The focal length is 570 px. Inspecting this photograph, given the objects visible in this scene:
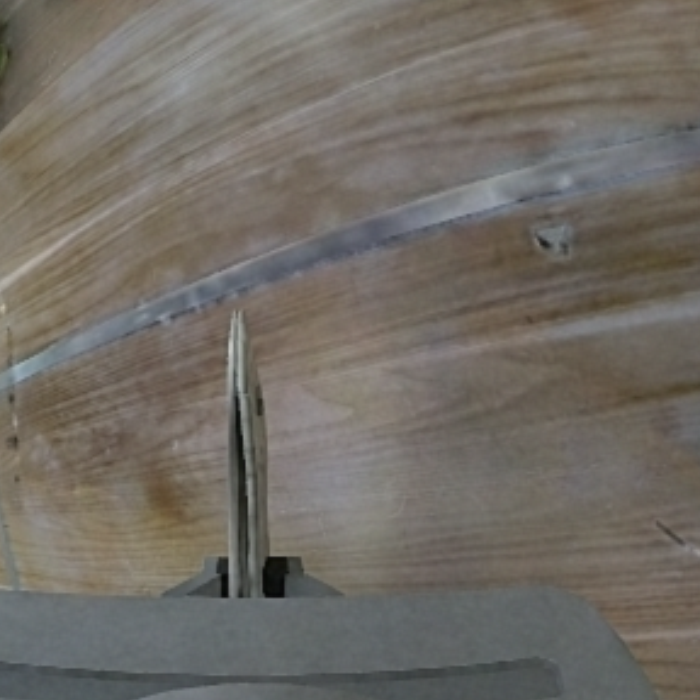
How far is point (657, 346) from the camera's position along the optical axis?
27.2cm

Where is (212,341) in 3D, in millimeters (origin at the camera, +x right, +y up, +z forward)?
(-96, 7, 395)

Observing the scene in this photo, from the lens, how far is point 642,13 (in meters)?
0.26

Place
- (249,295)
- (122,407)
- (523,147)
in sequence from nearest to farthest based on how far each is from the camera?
1. (523,147)
2. (249,295)
3. (122,407)

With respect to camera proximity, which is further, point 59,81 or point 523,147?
point 59,81

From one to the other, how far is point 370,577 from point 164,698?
0.991 feet

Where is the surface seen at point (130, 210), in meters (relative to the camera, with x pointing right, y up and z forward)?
(-0.170, 0.117, 0.425)

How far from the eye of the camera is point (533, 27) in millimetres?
288

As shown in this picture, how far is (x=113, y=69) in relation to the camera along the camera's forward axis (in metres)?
0.43

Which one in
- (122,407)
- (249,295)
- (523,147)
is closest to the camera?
(523,147)

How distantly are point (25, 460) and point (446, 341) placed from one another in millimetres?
446

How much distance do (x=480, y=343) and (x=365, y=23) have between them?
0.706 ft

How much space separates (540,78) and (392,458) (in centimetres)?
24.0

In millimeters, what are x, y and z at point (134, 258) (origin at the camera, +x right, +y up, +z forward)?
(-166, 76, 425)

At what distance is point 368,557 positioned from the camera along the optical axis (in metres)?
0.35

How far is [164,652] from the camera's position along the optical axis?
0.11m

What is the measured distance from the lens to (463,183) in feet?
1.03

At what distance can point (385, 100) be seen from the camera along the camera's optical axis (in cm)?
33.0

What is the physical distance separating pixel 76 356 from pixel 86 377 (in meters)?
0.02

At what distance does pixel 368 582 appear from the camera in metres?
0.35

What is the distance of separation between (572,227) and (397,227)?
101mm

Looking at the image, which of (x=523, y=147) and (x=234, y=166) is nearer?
(x=523, y=147)

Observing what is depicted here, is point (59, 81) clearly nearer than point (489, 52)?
No
